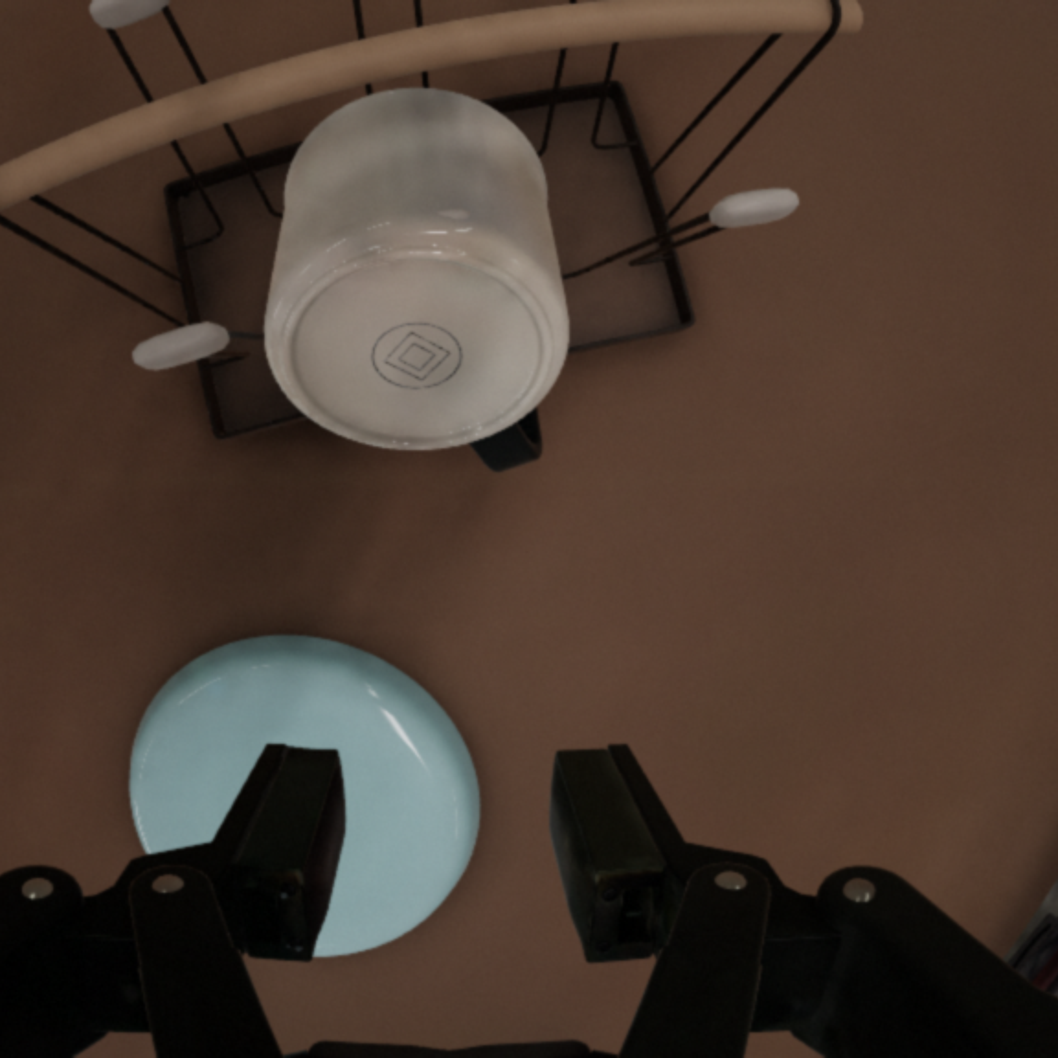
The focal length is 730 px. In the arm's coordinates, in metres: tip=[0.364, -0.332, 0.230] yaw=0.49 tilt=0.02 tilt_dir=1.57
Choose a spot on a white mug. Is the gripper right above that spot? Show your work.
White mug: at (403, 351)
Where the gripper would land: (440, 605)
Offset right in the image: about -0.011 m
Offset up in the image: about 0.098 m
Image right, in the arm's axes = (cos(yaw), sin(yaw)) = (cos(0.49), sin(0.49)) = (0.882, 0.471)
Image up, in the arm's axes = (-sin(yaw), cos(yaw)) = (-0.471, 0.882)
Move = offset right * image right + offset up * image up = -0.011 * (0.882, 0.471) + 0.098 * (-0.471, 0.882) = (-0.056, 0.081) m
New position = tip + move = (0.364, -0.332) + (-0.056, 0.081) = (0.308, -0.251) m
Length of the move = sqrt((-0.056)^2 + 0.081^2) = 0.098 m
Lined up (within 0.02 m)? 0.098 >= 0.02, so no
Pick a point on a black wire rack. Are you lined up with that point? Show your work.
Black wire rack: at (230, 252)
Where the gripper would land: (440, 605)
Offset right in the image: about -0.099 m
Offset up in the image: about 0.169 m
Image right, in the arm's axes = (cos(yaw), sin(yaw)) = (cos(0.49), sin(0.49)) = (0.882, 0.471)
Image up, in the arm's axes = (-sin(yaw), cos(yaw)) = (-0.471, 0.882)
Move = offset right * image right + offset up * image up = -0.099 * (0.882, 0.471) + 0.169 * (-0.471, 0.882) = (-0.167, 0.102) m
New position = tip + move = (0.364, -0.332) + (-0.167, 0.102) = (0.197, -0.230) m
Length of the move = sqrt((-0.167)^2 + 0.102^2) = 0.196 m
Lined up (within 0.02 m)? 0.196 >= 0.02, so no
